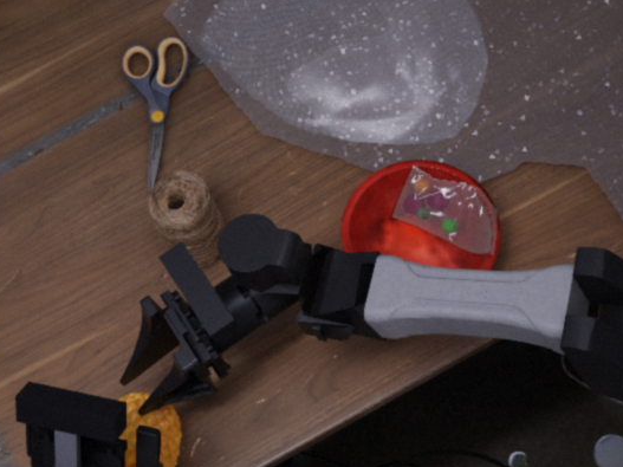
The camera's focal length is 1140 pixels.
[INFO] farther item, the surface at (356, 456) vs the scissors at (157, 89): surface at (356, 456)
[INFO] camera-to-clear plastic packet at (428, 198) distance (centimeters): 124
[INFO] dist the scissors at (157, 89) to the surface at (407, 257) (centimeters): 36
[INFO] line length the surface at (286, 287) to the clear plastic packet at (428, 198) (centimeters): 26
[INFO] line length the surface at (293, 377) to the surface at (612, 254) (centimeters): 39
